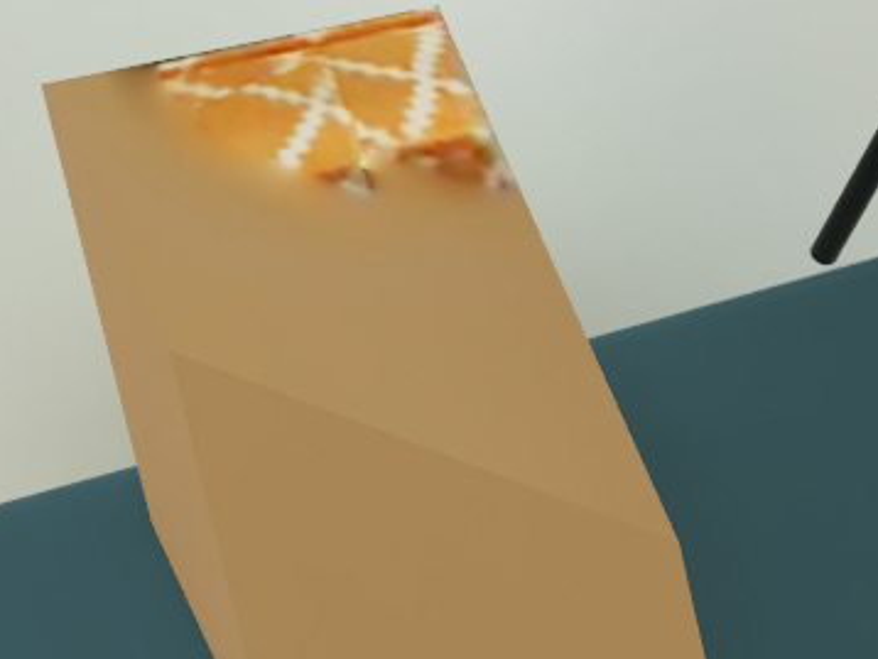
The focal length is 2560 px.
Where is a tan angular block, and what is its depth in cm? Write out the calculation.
Location: (494, 483)
Endpoints: (206, 641), (637, 448)
Apparent size = sqrt((637 - 206)^2 + (641 - 448)^2) = 472 px
Physical size ≈ 20.0 cm
Depth = focal length * physical size / apparent size = 2560 * 20.0 / 472 = 108.5 cm
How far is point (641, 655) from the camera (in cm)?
100.6
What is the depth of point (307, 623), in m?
1.043
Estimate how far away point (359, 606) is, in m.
1.035
